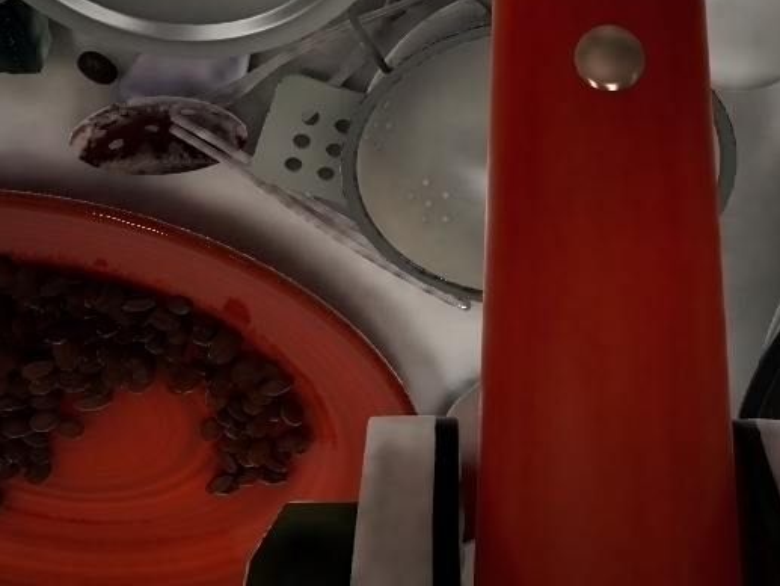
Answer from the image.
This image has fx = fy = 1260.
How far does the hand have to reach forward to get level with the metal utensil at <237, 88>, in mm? The metal utensil at <237, 88>: 235 mm.
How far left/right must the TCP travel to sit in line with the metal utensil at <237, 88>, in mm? Roughly 65 mm left for the metal utensil at <237, 88>.
